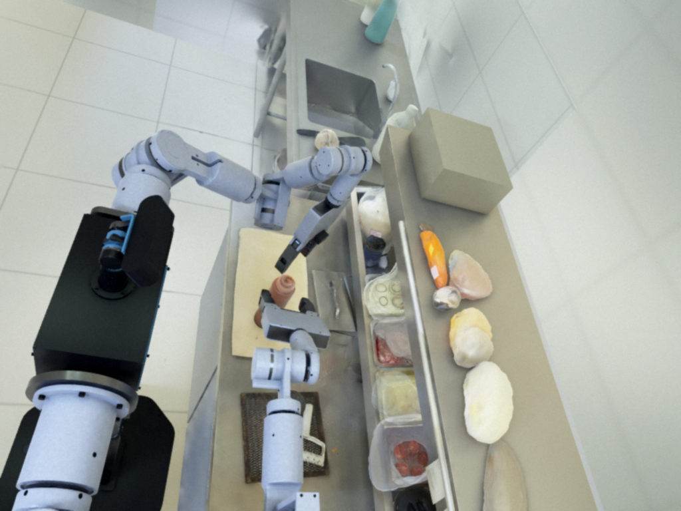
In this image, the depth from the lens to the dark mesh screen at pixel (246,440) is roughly 4.6 feet.
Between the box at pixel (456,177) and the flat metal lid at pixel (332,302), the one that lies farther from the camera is the flat metal lid.
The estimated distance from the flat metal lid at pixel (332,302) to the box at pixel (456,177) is 2.0 feet.
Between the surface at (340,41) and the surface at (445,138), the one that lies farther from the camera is the surface at (340,41).
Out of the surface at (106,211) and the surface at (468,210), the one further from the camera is the surface at (468,210).
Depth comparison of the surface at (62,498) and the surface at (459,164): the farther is the surface at (459,164).
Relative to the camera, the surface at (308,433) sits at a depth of 4.8 feet.
